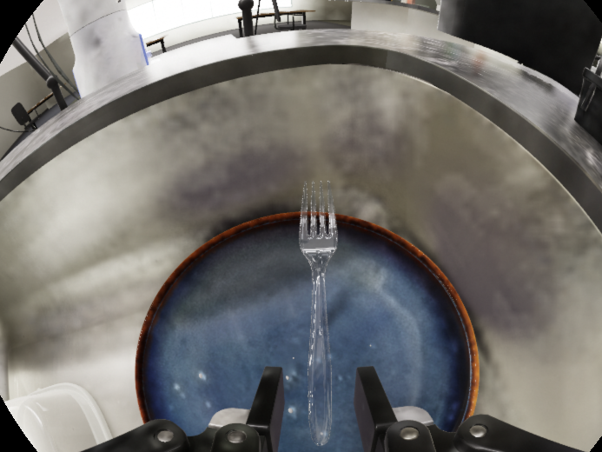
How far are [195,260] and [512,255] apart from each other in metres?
0.197

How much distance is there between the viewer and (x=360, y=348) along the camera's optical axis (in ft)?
0.439

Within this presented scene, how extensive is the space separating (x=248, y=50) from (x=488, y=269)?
180 mm

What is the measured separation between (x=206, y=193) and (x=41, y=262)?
0.173 meters

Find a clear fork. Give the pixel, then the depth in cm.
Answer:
(318,244), 16.8 cm

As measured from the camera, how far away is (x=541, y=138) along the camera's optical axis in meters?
0.059

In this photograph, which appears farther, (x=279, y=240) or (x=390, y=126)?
(x=279, y=240)

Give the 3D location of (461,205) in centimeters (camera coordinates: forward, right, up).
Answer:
(11.7, 9.1, 1.2)

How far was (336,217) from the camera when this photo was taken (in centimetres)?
17.7

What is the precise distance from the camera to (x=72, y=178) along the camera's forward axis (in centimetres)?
10.5

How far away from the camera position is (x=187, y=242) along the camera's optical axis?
0.589 ft

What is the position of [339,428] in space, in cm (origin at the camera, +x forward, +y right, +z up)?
(10.4, 2.0, -11.6)

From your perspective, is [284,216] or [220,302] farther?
[284,216]

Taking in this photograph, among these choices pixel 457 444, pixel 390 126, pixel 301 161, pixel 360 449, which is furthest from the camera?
pixel 301 161

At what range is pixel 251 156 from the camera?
15.3 centimetres

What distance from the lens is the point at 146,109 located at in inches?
4.10

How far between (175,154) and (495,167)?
175 millimetres

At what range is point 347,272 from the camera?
0.542 feet
